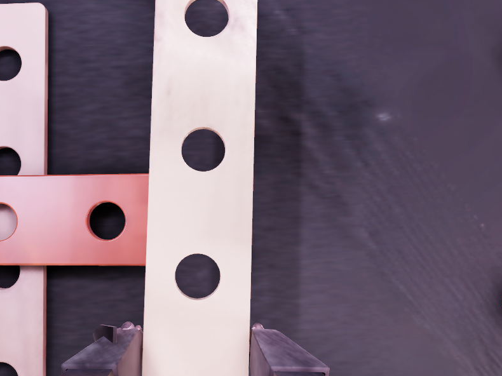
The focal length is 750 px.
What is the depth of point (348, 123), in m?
0.263
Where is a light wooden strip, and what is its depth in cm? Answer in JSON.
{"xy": [220, 322], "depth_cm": 20.0}
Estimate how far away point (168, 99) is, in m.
0.206
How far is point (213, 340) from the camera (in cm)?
20.0
